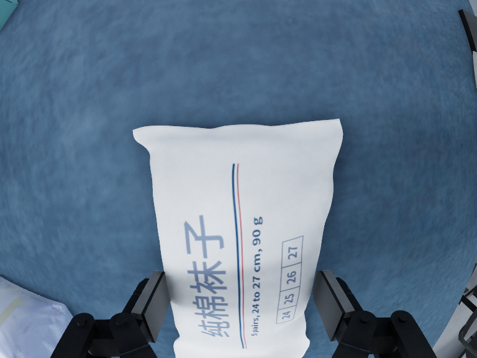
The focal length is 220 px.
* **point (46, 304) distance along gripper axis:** 0.007 meters
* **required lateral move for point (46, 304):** left
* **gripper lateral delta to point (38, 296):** left by 0.238 meters
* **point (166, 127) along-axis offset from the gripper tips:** 0.006 meters
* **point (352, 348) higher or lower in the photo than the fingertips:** lower
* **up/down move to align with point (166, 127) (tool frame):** up by 0.087 meters
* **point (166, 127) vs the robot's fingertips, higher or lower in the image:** higher
